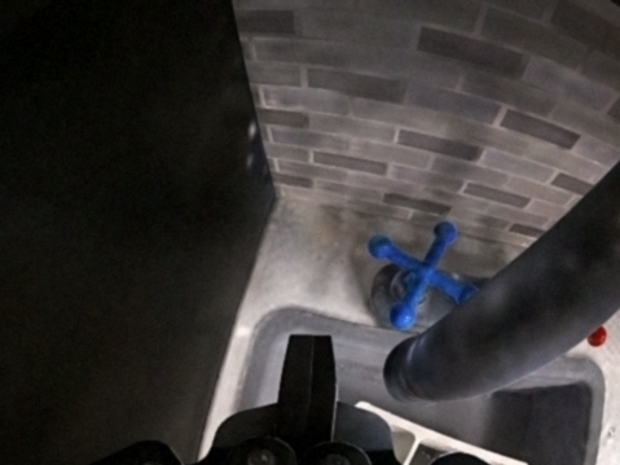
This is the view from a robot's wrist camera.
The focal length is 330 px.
the blue cross tap handle at pixel (421, 271) vertical alignment error from the tool axis, hand camera	4mm up
the blue cross tap handle at pixel (421, 271) side-to-side offset relative to the gripper	47mm right
Vertical TCP aim correction toward the surface at (576, 371) (wrist cam)	down
fingertip approach distance the blue cross tap handle at pixel (421, 271)	60mm
left or right from the fingertips to the surface at (354, 334)	right
distance, fingertips to the surface at (356, 336)	104mm
